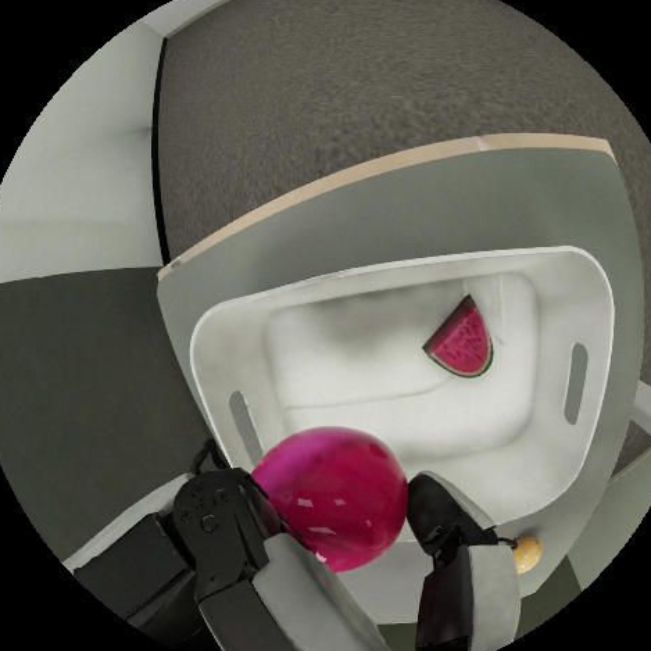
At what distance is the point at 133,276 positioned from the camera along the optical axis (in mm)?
407

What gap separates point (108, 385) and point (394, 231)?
47.7 centimetres

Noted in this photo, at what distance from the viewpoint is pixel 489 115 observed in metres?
0.672

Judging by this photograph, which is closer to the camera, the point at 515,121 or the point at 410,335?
the point at 410,335

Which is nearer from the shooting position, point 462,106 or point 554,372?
point 554,372

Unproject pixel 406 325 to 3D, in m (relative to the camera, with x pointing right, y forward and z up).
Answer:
(0.068, 0.204, 0.000)

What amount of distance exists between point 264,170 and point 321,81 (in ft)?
1.851

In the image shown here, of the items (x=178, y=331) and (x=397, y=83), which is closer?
(x=178, y=331)

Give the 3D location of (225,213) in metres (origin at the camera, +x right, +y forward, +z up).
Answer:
(-0.478, 1.044, 0.531)

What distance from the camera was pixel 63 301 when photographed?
0.245m

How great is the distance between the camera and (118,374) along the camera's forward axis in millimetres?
332

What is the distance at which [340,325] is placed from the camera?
0.710ft

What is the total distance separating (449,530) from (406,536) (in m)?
0.119

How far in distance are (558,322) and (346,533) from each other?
209 mm

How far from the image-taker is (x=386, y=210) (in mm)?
190

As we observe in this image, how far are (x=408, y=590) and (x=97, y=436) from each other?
2.228ft

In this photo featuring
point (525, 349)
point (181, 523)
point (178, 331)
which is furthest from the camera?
point (178, 331)

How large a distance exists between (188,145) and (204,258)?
1397 millimetres

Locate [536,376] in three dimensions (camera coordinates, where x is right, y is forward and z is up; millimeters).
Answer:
(201, 176, -50)

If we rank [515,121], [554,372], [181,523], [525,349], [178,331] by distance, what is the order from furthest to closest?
[515,121] → [178,331] → [525,349] → [554,372] → [181,523]

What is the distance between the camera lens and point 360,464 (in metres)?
0.088

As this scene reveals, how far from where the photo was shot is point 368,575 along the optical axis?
0.306 metres

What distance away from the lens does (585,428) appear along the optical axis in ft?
0.338
